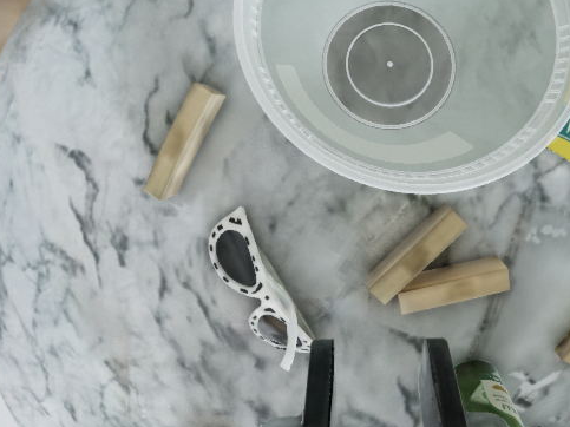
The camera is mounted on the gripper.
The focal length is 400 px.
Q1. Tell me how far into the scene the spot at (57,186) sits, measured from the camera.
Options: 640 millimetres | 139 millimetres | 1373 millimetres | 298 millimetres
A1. 298 millimetres

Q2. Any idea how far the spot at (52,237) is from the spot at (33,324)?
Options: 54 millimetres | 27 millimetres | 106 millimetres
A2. 106 millimetres

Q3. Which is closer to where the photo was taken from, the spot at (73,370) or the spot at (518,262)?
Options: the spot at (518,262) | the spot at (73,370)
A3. the spot at (518,262)

